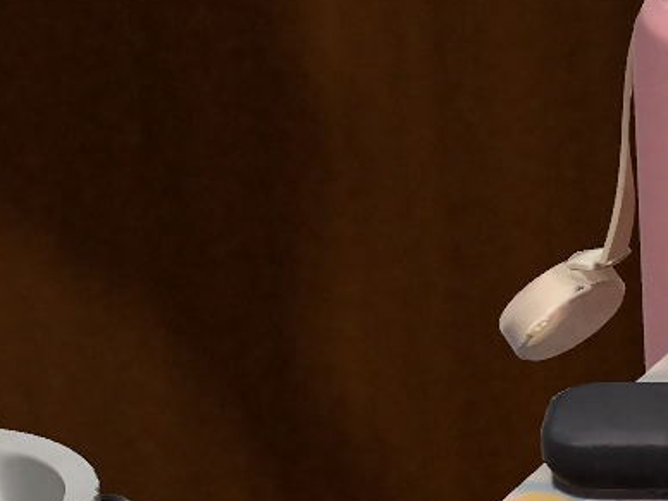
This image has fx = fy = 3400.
Is the black remote @ 658,419 less than 120 centimeters out from the lens? Return a boolean. true
Is the separation between the spot at pixel 656,314 and the camera under 44 centimeters? Return a boolean. false
i need the depth for the spot at pixel 625,250
(in cm) Round it. Just the number. 109
Could you tell me how far apart the spot at pixel 555,305 and the black remote @ 658,419 really are? (in cm) Round it. Just the number. 20
What distance is there between the spot at pixel 541,329 and the spot at pixel 625,250? (in cm) Round it. Just the number. 4
Are the camera and the spot at pixel 541,329 separated by more than 60 centimeters? Return a boolean. true
For this image, determine the depth of the spot at pixel 555,305. (in cm) Round it. Just the number. 107
